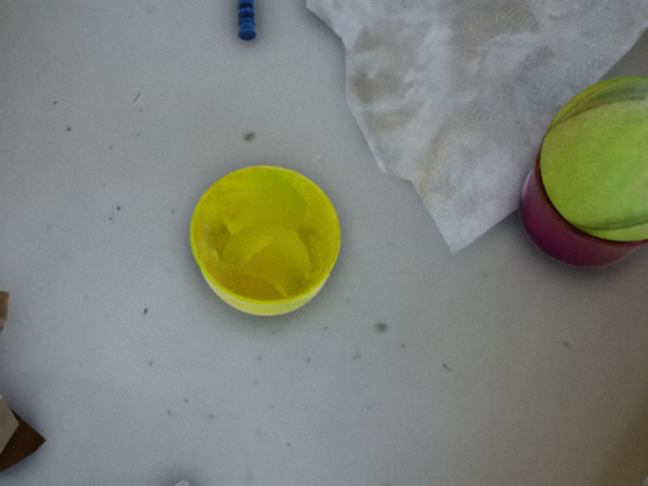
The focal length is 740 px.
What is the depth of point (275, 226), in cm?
31.8
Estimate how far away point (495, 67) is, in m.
0.335
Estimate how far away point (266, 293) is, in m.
0.305
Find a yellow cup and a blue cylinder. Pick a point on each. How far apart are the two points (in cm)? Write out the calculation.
Yellow cup: pixel (241, 231), depth ≈ 31.6 cm
Blue cylinder: pixel (246, 6), depth ≈ 35.7 cm
Gap in the image plane ≈ 10.9 cm
Depth gap = 35.7 − 31.6 = 4.1 cm
Straight-line distance = √(gap in the image plane² + depth gap²) = √(10.9² + 4.1²) = 11.6 cm
